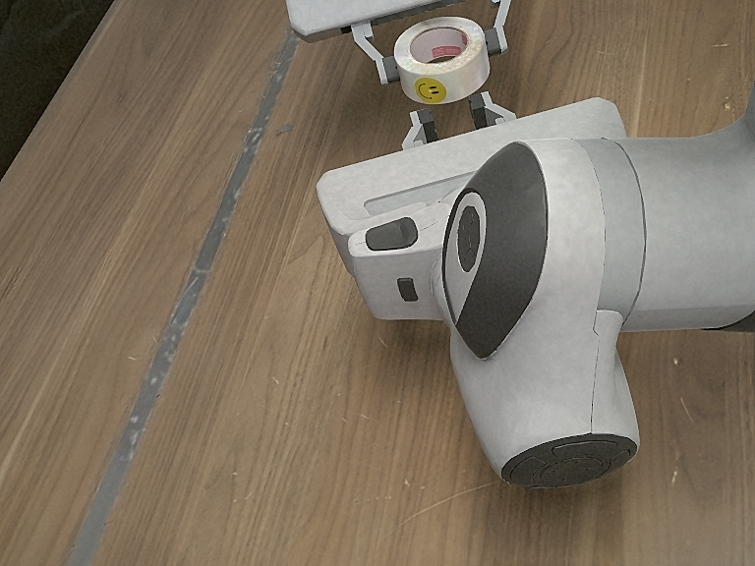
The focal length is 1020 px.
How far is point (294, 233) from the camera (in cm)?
89.6
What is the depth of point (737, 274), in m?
0.469
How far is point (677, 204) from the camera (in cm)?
45.9
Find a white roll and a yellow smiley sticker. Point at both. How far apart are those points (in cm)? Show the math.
White roll: at (459, 70), depth ≈ 71.5 cm
Yellow smiley sticker: at (431, 90), depth ≈ 72.6 cm
Difference across the image ≈ 2.3 cm
Depth difference = 72.6 - 71.5 = 1.1 cm
Distance = √(difference across the image² + depth difference²) = √(2.3² + 1.1²) = 2.5 cm
